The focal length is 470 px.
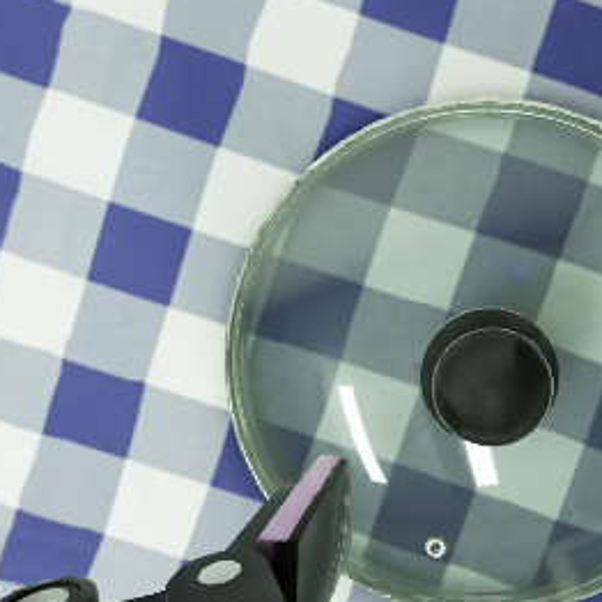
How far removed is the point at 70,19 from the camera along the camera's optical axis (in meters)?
0.27

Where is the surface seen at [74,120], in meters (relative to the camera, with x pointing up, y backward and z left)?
(0.087, -0.277, 0.087)

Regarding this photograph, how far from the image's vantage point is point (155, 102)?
262 mm

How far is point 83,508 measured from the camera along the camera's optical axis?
11.45 inches

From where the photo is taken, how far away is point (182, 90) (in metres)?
0.26

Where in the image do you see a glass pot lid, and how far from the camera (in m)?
(502,423), 0.154 m

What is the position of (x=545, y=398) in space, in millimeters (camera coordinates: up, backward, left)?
(-37, -152, -96)

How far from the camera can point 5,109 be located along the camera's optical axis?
28.8 cm

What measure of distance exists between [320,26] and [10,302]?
7.96 inches

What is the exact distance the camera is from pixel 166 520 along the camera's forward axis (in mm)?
275

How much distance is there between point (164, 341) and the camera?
0.882 ft

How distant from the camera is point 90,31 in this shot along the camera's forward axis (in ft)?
0.89
